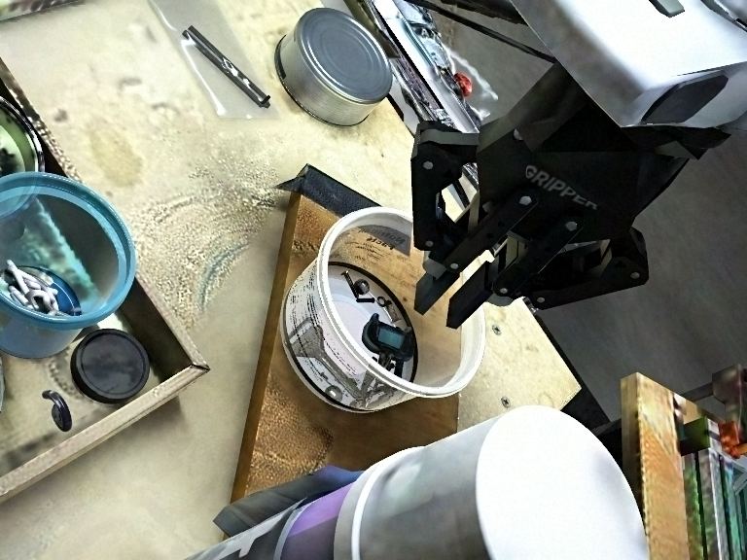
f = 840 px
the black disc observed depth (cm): 42.6
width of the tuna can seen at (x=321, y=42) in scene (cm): 8.3
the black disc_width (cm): 3.8
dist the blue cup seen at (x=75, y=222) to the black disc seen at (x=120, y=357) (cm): 7.2
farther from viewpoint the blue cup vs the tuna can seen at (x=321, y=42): tuna can
